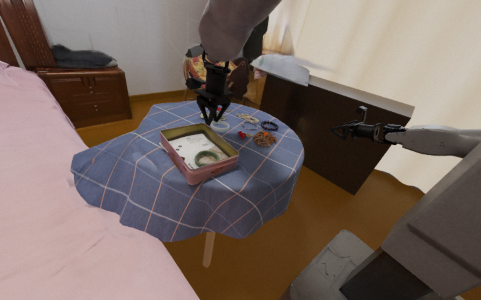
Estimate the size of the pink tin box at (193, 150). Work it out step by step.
Real span ≈ 16.2 cm
Edge pixels: (171, 160), (222, 138)
Apparent span = √((222 - 171)² + (160 - 138)²) = 56 px
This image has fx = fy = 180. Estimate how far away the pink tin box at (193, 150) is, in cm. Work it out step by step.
Distance from the camera = focal length × real span / apparent span = 180 × 16.2 / 56 = 52.1 cm
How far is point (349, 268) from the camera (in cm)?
78.1
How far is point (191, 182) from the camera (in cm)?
44.3
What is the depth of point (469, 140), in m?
0.540
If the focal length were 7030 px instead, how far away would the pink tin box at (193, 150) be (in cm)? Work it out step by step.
Distance from the camera = focal length × real span / apparent span = 7030 × 16.2 / 56 = 2033.7 cm
